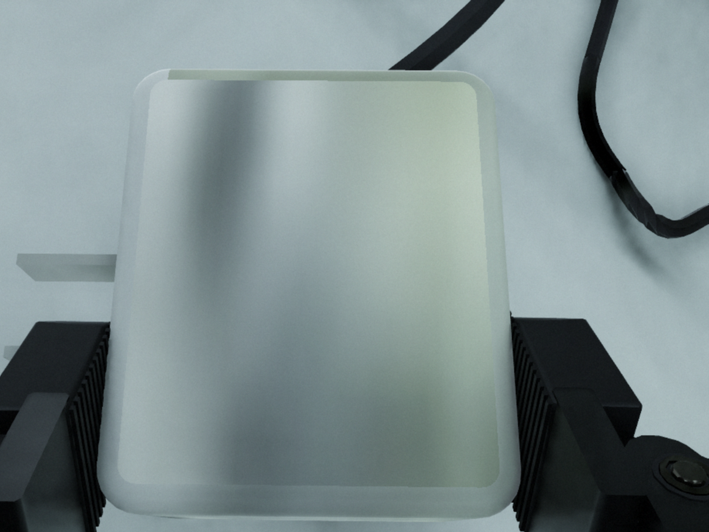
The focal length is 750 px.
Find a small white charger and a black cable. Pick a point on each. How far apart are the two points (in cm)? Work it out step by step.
Small white charger: at (298, 257), depth ≈ 8.5 cm
Black cable: at (584, 104), depth ≈ 19.3 cm
Difference in the image plane ≈ 8.5 cm
Depth difference = 19.3 − 8.5 = 10.8 cm
Total distance = √(difference in the image plane² + depth difference²) = √(8.5² + 10.8²) = 13.7 cm
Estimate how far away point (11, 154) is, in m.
0.191
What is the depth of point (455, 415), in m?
0.079
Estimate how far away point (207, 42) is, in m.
0.203
